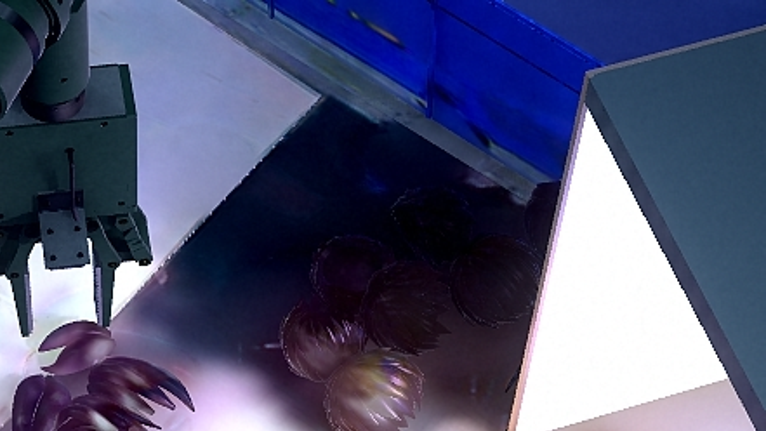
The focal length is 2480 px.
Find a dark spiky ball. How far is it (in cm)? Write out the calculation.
Position in the image: (400, 325)
Endpoints: (359, 306), (445, 306)
Apparent size = 445 - 359 = 86 px
True size ≈ 5.7 cm
Distance from the camera = focal length × true size / apparent size = 2480 × 5.7 / 86 = 164.4 cm
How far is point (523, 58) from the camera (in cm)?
162.8
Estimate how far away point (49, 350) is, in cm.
162.9
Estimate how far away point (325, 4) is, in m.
1.743
